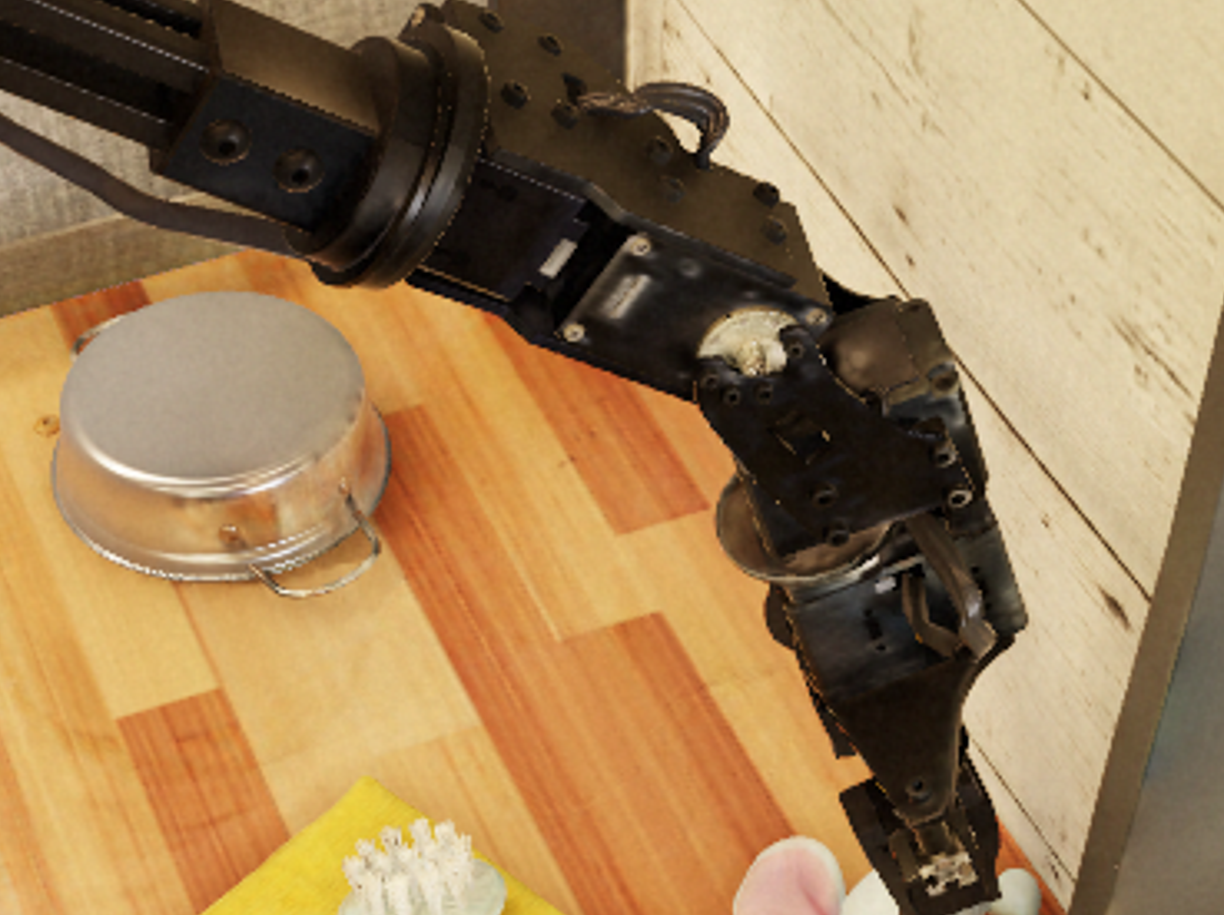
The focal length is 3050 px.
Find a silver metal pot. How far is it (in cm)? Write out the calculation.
Location: (276, 445)
Edges: (59, 415), (390, 462)
Size in the image = sqrt((390 - 59)**2 + (462 - 415)**2) = 334 px
Real size ~ 9.3 cm
Distance = focal length * real size / size in the image = 3050 * 9.3 / 334 = 84.9 cm
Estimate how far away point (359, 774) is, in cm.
78.4
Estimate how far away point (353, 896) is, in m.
0.733
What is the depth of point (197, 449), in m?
0.827
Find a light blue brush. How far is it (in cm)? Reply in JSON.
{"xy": [386, 910], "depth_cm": 72.3}
